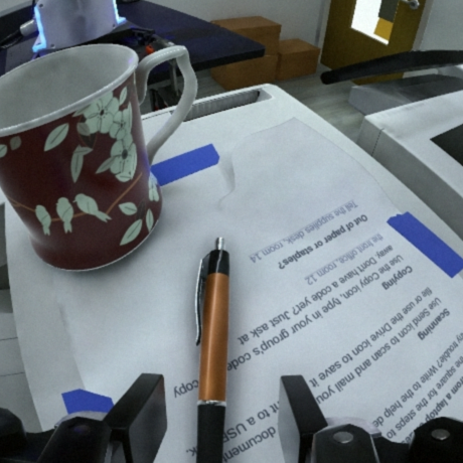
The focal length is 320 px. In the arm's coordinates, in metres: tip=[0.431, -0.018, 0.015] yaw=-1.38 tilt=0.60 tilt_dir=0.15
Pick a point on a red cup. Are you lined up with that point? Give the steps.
Red cup: pixel (49, 154)
Spot straight below the gripper: (222, 409)
Gap right in the image ~ -0.069 m
Gap up in the image ~ 0.075 m
Image right, in the arm's axes = (cos(yaw), sin(yaw)) = (cos(-1.38), sin(-1.38)) = (0.190, -0.982)
Image up, in the arm's axes = (-sin(yaw), cos(yaw)) = (0.982, 0.190)
Move = gap right * image right + gap up * image up = -0.069 * (0.190, -0.982) + 0.075 * (0.982, 0.190) = (0.061, 0.082) m
Goal = tip + move = (0.431, -0.018) + (0.061, 0.082) = (0.492, 0.064) m
Distance to move = sqrt(0.061**2 + 0.082**2) = 0.102 m
Lined up (within 0.02 m)? 0.102 >= 0.02, so no
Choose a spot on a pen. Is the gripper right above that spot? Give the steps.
Pen: pixel (217, 301)
Spot straight below the gripper: (222, 409)
Gap right in the image ~ -0.003 m
Gap up in the image ~ 0.049 m
Image right, in the arm's axes = (cos(yaw), sin(yaw)) = (cos(-1.38), sin(-1.38)) = (0.190, -0.982)
Image up, in the arm's axes = (-sin(yaw), cos(yaw)) = (0.982, 0.190)
Move = gap right * image right + gap up * image up = -0.003 * (0.190, -0.982) + 0.049 * (0.982, 0.190) = (0.048, 0.012) m
Goal = tip + move = (0.431, -0.018) + (0.048, 0.012) = (0.479, -0.006) m
Distance to move = sqrt(0.048**2 + 0.012**2) = 0.049 m
Lined up (within 0.02 m)? 0.049 >= 0.02, so no
